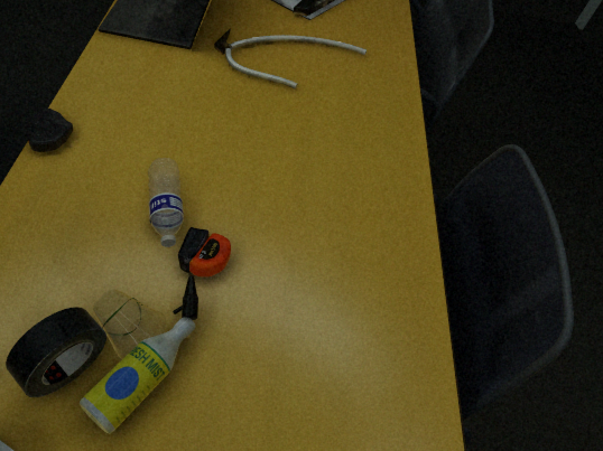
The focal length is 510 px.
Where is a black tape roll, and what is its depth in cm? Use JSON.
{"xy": [62, 358], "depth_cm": 77.0}
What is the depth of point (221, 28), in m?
1.427
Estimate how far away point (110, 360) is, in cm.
80.4
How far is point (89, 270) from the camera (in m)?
0.897
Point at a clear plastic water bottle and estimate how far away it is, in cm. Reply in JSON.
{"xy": [161, 197], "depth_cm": 94.5}
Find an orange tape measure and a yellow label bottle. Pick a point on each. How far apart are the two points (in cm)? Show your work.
Orange tape measure: pixel (204, 259), depth ≈ 90.0 cm
Yellow label bottle: pixel (132, 369), depth ≈ 73.8 cm
Offset in the image plane ≈ 15.5 cm
Depth offset = 90.0 - 73.8 = 16.2 cm
Distance = √(offset in the image plane² + depth offset²) = √(15.5² + 16.2²) = 22.4 cm
